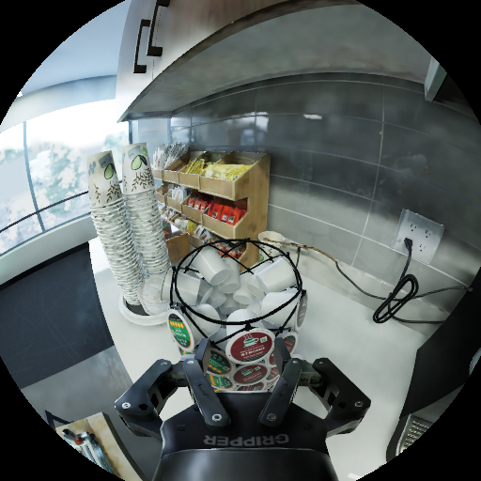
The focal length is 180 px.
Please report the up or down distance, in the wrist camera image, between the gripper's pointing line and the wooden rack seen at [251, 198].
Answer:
0.222m up
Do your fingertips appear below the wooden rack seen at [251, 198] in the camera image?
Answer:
yes
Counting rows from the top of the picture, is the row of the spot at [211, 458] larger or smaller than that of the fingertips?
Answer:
larger
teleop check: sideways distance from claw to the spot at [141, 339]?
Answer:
0.253m left
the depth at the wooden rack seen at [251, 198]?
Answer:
about 0.521m
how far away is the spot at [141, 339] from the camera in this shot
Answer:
about 0.371m
